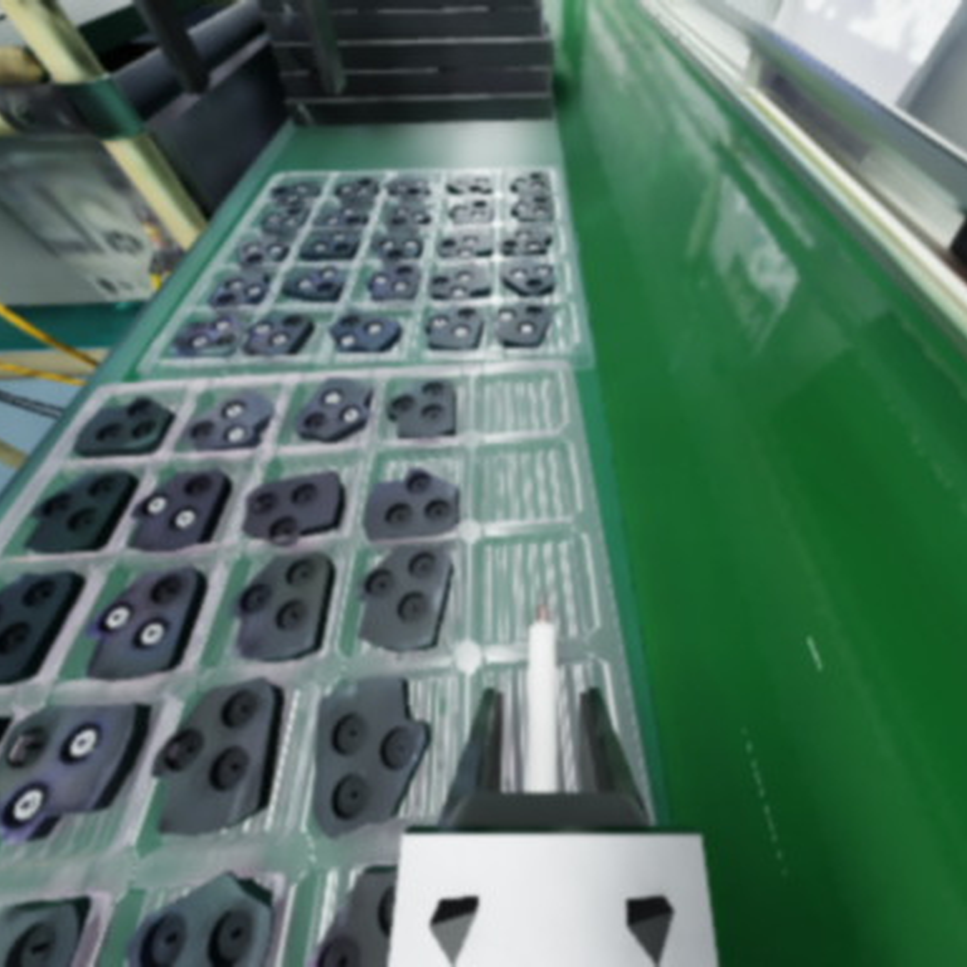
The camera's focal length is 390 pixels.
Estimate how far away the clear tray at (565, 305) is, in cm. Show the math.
Physical size ≈ 30.0 cm
Edges: (199, 277), (576, 266)
Size in pixels = √((576 − 199)² + (277 − 266)²) = 377 px
Depth = focal length × physical size / size in pixels = 390 × 30.0 / 377 = 31.0 cm
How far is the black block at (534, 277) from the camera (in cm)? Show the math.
Physical size ≈ 4.2 cm
Edges: (503, 277), (556, 277)
Size in pixels = 556 − 503 = 53 px
Depth = focal length × physical size / size in pixels = 390 × 4.2 / 53 = 30.9 cm
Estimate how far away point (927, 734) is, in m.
0.159
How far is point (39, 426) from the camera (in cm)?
122.8
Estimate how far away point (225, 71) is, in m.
0.461
